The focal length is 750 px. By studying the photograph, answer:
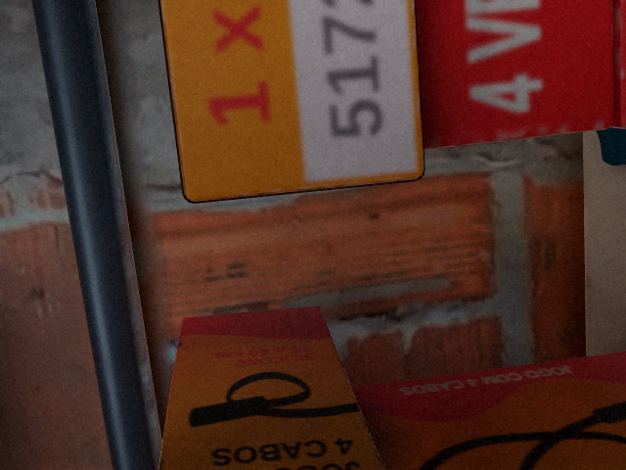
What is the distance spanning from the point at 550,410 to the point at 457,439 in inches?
1.56

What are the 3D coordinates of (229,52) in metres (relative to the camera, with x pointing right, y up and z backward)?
(-0.008, 0.016, -0.067)

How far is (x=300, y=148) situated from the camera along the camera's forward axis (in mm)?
69

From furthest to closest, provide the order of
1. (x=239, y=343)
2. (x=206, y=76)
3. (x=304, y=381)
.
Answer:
(x=239, y=343)
(x=304, y=381)
(x=206, y=76)

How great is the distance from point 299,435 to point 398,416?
0.091 meters

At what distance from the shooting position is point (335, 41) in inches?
2.67

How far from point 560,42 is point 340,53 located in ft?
0.089

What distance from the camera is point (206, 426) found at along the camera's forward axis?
19.7 centimetres

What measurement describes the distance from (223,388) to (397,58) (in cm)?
16.7

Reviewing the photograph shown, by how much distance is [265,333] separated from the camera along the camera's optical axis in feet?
0.860

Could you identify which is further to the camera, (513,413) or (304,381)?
(513,413)

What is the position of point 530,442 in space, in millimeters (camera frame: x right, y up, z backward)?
(73, -70, -251)

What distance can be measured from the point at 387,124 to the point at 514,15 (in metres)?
0.021

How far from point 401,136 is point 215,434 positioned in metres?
0.141

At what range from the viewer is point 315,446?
7.24 inches

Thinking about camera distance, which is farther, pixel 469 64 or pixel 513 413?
pixel 513 413

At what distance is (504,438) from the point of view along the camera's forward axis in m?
0.254

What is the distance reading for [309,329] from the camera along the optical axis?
0.264 metres

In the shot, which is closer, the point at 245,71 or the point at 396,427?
the point at 245,71

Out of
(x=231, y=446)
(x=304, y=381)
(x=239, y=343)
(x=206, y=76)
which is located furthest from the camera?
(x=239, y=343)

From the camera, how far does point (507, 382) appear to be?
29.3 centimetres

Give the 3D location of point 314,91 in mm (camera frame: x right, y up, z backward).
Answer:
(0, 13, -69)

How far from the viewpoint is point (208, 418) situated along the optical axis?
0.660 ft
